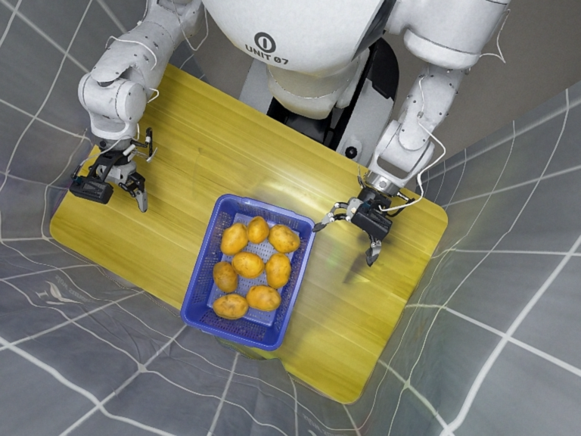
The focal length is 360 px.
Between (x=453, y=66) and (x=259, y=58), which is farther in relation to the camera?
(x=259, y=58)

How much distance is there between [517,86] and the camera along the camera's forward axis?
1794 millimetres

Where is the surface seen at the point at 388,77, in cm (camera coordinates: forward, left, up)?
(144.6, -39.0, 55.8)

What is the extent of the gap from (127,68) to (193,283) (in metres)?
0.496

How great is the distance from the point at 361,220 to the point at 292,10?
34.5 centimetres

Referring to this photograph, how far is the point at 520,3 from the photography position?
1.829 metres

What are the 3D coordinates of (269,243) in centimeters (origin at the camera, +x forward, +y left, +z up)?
(97.8, 5.6, -6.8)

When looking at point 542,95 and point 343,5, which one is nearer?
point 343,5

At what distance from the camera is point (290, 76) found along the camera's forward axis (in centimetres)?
77.0

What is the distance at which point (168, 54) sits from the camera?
78.3cm

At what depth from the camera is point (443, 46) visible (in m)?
0.501

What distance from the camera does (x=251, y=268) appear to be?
94.4cm

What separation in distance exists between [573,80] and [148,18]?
1991mm

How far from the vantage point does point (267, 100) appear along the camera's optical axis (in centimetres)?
143.2

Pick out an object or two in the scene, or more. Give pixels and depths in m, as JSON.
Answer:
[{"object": "yellow brown potato", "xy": [225, 272], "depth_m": 0.934}, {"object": "blue plastic basket", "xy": [227, 203], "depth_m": 0.945}]

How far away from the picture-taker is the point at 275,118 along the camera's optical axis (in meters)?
1.507

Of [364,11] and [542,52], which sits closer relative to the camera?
[364,11]

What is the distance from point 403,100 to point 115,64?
147.0 centimetres
